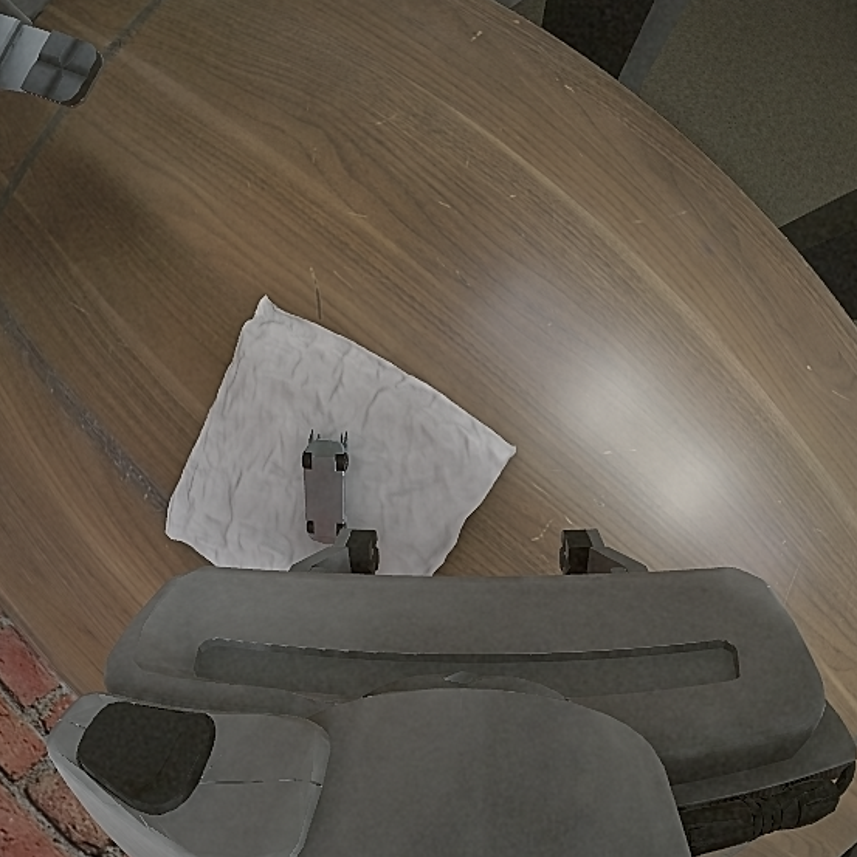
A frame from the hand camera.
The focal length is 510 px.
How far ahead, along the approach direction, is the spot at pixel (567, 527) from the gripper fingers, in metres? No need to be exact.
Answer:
0.12 metres
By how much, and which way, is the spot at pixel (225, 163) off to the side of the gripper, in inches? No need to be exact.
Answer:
Left 7 inches
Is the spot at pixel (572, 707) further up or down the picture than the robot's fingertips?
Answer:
Down
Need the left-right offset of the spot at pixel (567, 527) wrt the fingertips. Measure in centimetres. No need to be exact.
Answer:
Right 7 centimetres
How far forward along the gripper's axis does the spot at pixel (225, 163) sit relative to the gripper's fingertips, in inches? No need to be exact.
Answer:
7 inches
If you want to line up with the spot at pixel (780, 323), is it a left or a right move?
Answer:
Right
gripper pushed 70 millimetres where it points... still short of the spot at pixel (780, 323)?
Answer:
Yes
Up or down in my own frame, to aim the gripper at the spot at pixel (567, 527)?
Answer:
Down
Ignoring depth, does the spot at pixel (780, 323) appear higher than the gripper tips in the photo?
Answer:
Yes
